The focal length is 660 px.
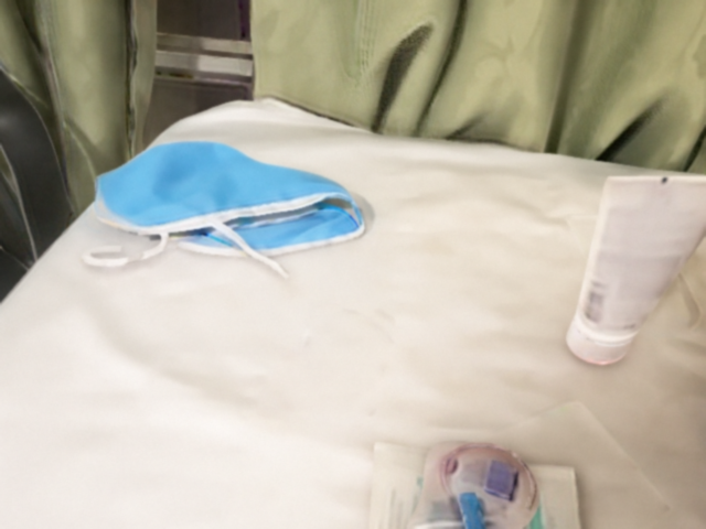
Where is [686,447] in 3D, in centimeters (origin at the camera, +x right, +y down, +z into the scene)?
(19.9, 10.9, 39.5)

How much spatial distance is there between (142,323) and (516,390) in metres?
0.263

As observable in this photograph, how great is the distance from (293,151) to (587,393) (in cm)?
37.6

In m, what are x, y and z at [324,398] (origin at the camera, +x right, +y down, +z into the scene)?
(-0.018, 0.085, 0.422)

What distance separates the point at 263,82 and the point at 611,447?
52.5 centimetres

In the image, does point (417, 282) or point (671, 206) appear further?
point (417, 282)

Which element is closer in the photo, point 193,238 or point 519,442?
point 519,442

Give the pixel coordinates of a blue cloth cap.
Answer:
(236, 220)

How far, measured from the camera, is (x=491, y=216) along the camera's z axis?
581 mm

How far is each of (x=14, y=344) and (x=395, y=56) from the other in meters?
0.415

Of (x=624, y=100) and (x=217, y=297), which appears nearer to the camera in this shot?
(x=217, y=297)

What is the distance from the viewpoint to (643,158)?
680 millimetres

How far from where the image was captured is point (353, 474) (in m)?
0.379

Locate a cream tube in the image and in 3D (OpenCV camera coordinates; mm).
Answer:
[627,229], at (158, -20, 383)

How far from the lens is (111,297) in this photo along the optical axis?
495 millimetres

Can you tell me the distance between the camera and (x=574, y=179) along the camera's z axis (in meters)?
0.631

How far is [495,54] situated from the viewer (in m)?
0.612

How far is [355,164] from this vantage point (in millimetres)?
648

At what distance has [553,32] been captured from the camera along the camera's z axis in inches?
23.46
